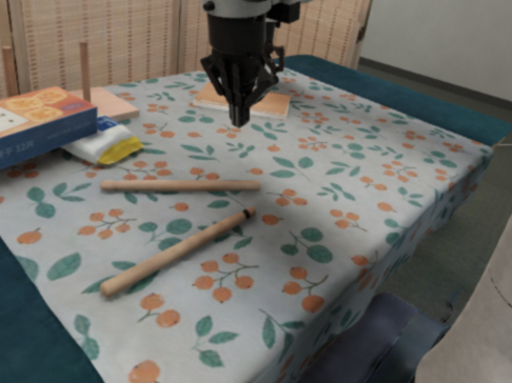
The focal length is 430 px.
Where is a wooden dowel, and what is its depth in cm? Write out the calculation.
Position in the image: (163, 183)
Edges: (100, 185), (261, 185)
Span in the image = 261 - 100 = 161 px
True span ≈ 23.5 cm
Depth = focal length × true span / span in the image = 430 × 23.5 / 161 = 62.8 cm
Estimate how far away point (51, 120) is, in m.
0.621
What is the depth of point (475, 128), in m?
1.082
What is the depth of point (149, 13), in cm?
121.0
